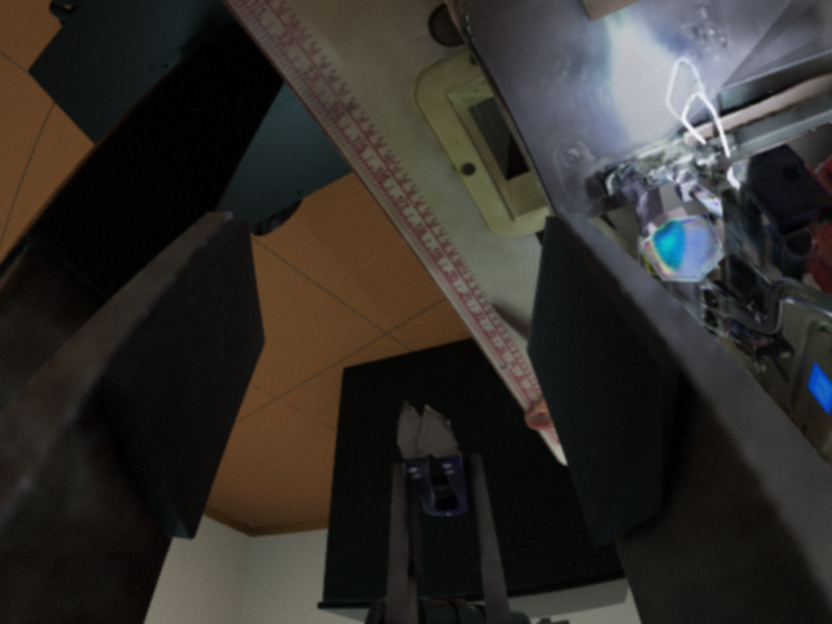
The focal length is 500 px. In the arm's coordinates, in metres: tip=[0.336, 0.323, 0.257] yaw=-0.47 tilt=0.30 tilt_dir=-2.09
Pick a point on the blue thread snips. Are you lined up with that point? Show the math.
Blue thread snips: pixel (426, 428)
Where the gripper would land: (402, 1)
Offset right in the picture ~ 0.009 m
Offset up in the picture ~ -0.080 m
Picture right, in the arm's axes = (cos(yaw), sin(yaw)) = (cos(-0.47), sin(-0.47)) = (0.892, -0.453)
Picture up, in the arm's axes = (-sin(yaw), cos(yaw)) = (0.453, 0.892)
Move = offset right * picture right + offset up * picture up = 0.009 * (0.892, -0.453) + (-0.080) * (0.453, 0.892) = (-0.028, -0.075) m
Target = tip + move = (0.336, 0.323) + (-0.028, -0.075) = (0.308, 0.248) m
Length of the move = sqrt((-0.028)**2 + (-0.075)**2) = 0.080 m
Lined up (within 0.02 m)? 0.080 >= 0.02, so no
